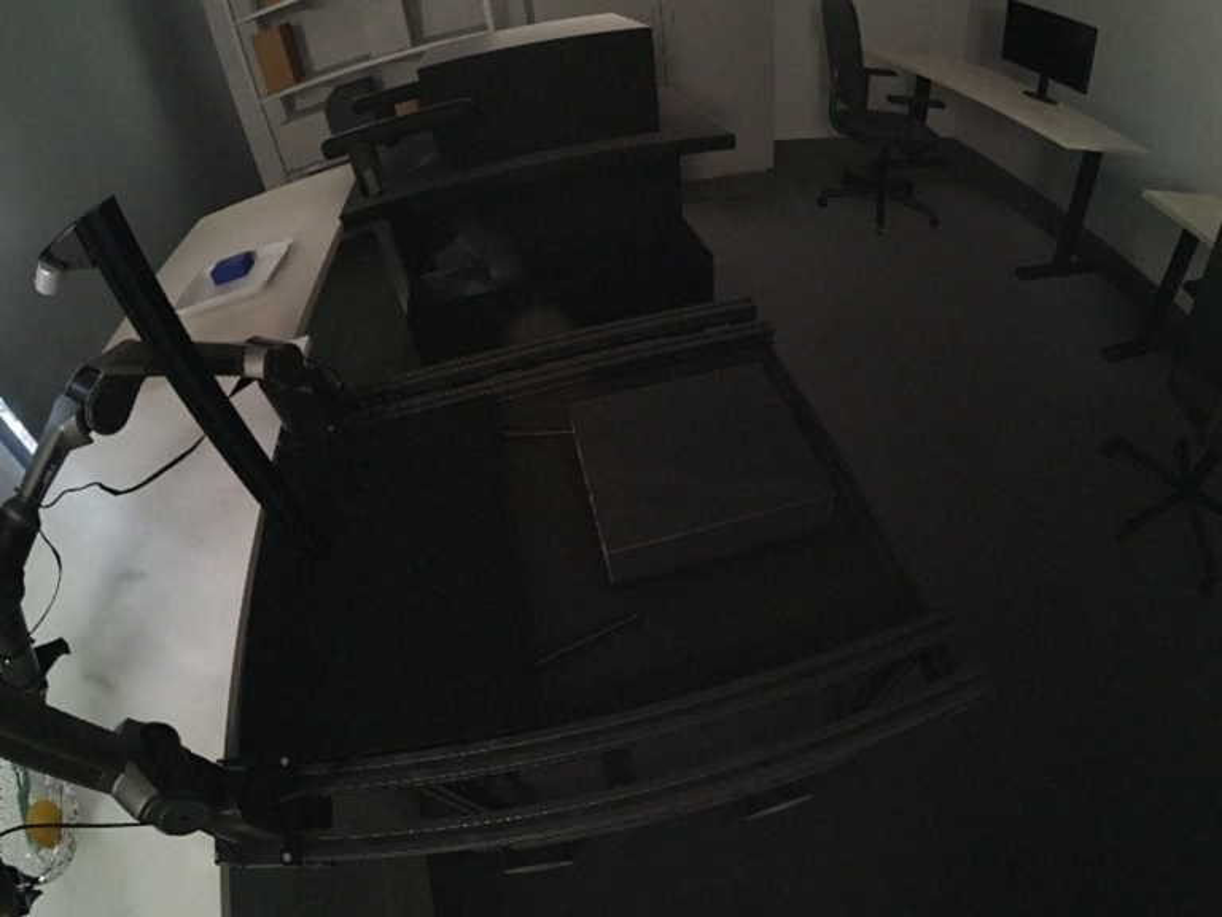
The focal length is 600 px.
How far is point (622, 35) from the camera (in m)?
1.348
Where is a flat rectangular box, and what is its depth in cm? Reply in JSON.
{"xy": [745, 452], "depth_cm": 67.2}
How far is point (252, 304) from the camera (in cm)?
121.4
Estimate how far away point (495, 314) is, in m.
1.867
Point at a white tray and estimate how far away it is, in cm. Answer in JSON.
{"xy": [204, 285], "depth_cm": 135.0}
